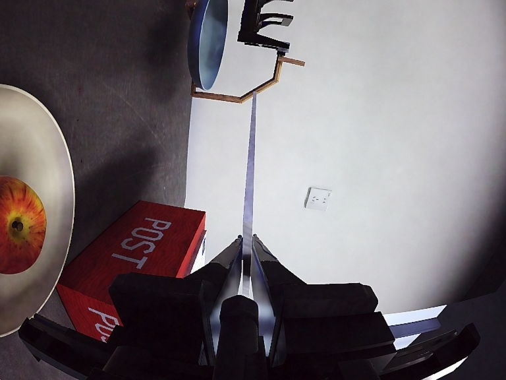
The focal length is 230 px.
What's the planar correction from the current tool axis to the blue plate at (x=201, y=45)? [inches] Move 3.5 in left and 8.0 in up.
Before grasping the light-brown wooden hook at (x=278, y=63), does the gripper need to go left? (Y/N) N.
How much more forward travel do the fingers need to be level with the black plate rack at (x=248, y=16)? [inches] 8.7 in.
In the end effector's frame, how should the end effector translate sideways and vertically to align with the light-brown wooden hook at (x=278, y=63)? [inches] You'd move 1.8 in right and 6.5 in up.
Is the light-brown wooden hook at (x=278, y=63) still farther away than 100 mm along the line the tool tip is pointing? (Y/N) Y.
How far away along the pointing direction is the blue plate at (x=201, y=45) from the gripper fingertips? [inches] I'd say 11.6 in.
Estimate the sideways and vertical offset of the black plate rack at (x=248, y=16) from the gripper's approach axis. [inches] Move 0.2 in left and 8.8 in up.
